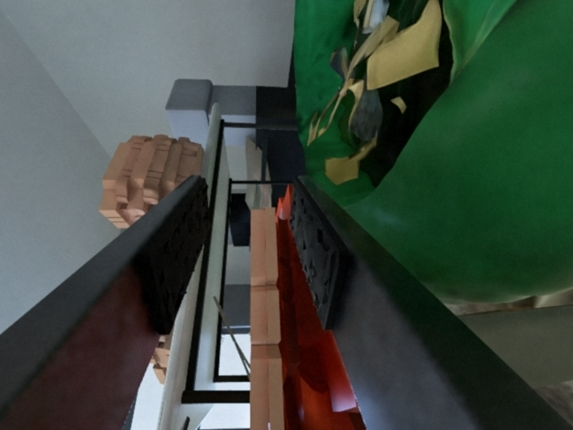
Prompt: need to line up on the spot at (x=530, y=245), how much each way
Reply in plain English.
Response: Move 33.6 centimetres to the right and 11.3 centimetres down.

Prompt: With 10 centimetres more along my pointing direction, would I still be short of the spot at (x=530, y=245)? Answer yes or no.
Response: Yes.

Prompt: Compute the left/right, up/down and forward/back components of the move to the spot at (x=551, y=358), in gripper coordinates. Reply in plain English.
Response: Measured from the fingertips in gripper coordinates, the spot at (x=551, y=358) lies 22.9 centimetres to the right, 13.9 centimetres down and 1.5 centimetres forward.

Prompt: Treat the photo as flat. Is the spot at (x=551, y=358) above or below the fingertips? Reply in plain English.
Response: In the photo, the spot at (x=551, y=358) is below the fingertips.

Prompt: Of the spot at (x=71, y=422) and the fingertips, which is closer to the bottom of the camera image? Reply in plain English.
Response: The spot at (x=71, y=422) is nearer the bottom of the camera image than the fingertips.

